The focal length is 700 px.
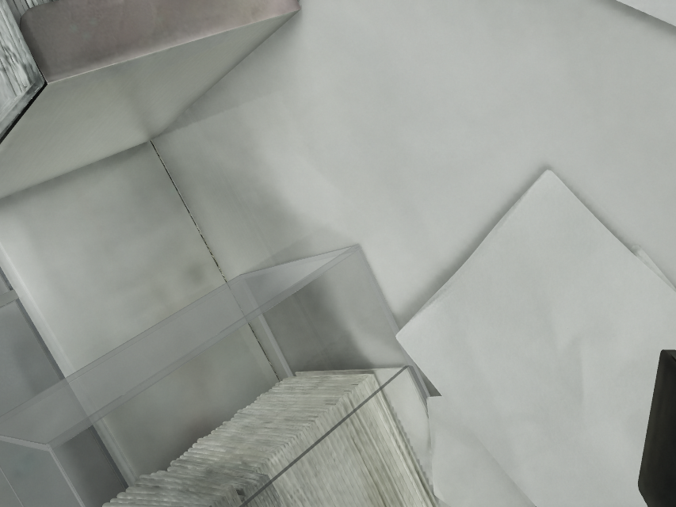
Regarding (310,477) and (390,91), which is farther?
(310,477)

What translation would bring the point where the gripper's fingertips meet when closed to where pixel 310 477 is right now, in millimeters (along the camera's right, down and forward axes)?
(-8, 87, 219)

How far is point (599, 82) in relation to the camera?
0.21m

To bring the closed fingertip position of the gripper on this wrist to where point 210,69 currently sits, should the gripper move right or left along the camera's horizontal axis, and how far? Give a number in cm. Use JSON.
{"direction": "left", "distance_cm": 5.2}

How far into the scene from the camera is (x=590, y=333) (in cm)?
25.0

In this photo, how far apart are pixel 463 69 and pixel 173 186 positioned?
223 mm

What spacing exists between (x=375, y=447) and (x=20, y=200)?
221mm

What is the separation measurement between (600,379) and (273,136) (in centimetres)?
18.1

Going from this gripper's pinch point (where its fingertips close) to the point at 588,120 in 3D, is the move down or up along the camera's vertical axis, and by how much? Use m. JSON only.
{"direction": "up", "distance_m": 0.058}

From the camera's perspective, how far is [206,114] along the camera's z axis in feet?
1.19

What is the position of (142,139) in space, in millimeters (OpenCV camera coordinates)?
(-109, -64, 390)

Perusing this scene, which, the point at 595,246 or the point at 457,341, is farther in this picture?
the point at 457,341

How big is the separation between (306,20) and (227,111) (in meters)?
0.08

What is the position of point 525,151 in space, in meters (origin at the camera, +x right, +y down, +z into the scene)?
(0.065, -0.035, 0.242)

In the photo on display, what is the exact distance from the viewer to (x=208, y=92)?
354mm

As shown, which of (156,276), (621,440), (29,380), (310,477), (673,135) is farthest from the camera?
(156,276)

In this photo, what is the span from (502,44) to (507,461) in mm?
178

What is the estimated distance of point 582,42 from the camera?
212 millimetres

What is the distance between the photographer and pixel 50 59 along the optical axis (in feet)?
0.72

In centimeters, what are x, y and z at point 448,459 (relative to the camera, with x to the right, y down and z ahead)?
(5.3, 9.9, 33.4)

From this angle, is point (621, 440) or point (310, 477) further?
point (310, 477)

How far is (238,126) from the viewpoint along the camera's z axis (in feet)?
1.14

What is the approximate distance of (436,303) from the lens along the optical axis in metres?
0.30

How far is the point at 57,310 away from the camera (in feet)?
1.19

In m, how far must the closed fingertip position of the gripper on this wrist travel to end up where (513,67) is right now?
0.17

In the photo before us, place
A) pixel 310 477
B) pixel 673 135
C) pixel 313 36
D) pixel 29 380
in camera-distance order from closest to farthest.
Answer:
pixel 673 135
pixel 313 36
pixel 310 477
pixel 29 380

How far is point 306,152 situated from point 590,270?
0.463ft
